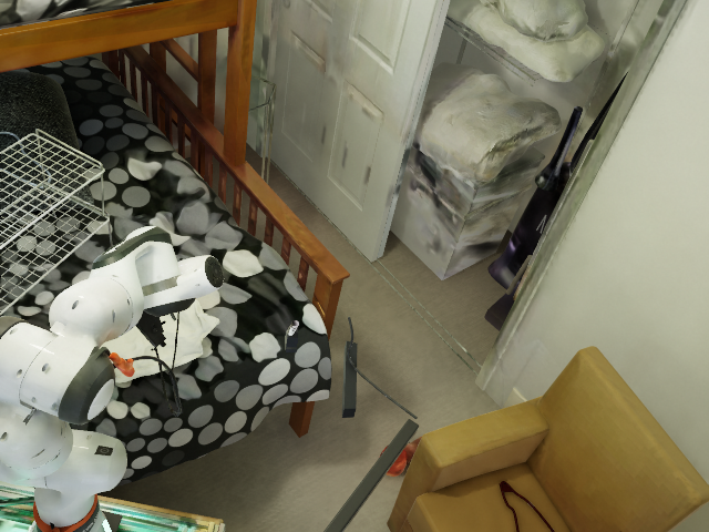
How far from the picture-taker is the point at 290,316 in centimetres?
216.3

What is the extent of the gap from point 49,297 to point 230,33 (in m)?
0.911

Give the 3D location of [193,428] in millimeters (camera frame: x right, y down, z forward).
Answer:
(-461, 464, 2031)

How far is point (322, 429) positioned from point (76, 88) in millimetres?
1590

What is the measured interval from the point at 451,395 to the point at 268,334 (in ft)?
3.693

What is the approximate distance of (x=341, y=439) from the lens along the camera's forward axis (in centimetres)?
274.7

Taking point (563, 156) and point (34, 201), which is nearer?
point (34, 201)

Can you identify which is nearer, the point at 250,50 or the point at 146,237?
the point at 146,237

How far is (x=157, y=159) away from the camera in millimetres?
2411

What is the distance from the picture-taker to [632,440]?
1.916 metres

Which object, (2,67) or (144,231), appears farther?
(2,67)

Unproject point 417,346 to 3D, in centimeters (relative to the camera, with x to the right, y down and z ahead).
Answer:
(27.6, 35.4, 312.6)

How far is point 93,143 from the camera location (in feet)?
8.044

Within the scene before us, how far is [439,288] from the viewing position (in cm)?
339.1

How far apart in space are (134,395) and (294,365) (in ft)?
1.613

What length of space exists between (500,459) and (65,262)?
144.4 centimetres

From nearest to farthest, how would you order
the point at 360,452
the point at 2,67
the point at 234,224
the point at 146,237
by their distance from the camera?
the point at 146,237 → the point at 2,67 → the point at 234,224 → the point at 360,452

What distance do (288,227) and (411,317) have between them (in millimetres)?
1214

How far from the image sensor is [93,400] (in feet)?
3.451

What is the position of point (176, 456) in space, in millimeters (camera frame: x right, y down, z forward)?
(-509, 543, 2030)

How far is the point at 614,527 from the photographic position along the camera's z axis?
6.571ft

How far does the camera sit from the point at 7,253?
83.00 inches

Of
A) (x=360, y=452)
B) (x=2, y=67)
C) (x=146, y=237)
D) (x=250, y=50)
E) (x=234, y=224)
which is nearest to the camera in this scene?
(x=146, y=237)
